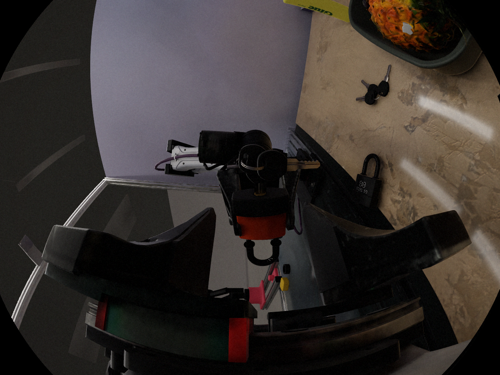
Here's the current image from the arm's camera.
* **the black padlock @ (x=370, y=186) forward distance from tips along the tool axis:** 8.3 cm
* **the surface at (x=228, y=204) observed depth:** 24.7 cm
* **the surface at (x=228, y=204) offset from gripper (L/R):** Left: 3.3 cm
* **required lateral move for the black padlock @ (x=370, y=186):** Right
